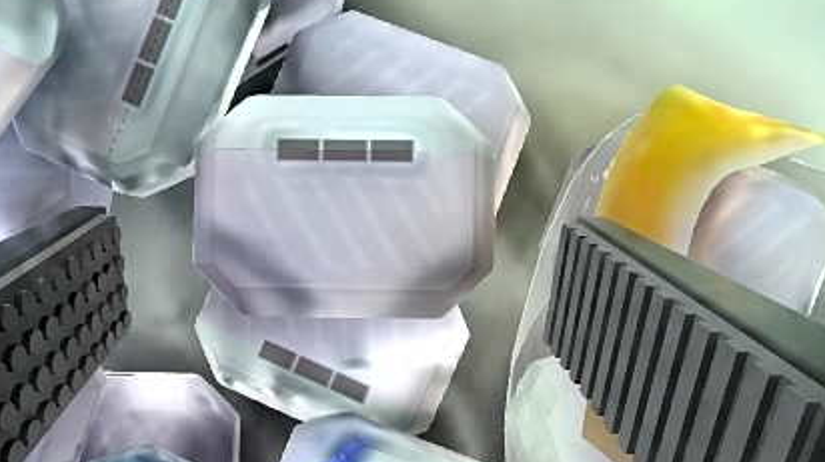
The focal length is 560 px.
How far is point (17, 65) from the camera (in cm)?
9.2
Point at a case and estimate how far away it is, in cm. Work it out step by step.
Position in the image: (301, 245)
Edges: (194, 207), (494, 207)
Apparent size = 494 − 194 = 300 px
True size ≈ 5.7 cm
Distance = focal length × true size ÷ apparent size = 560 × 5.7 ÷ 300 = 10.6 cm
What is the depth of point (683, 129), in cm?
10.2
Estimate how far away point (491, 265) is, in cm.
10.7
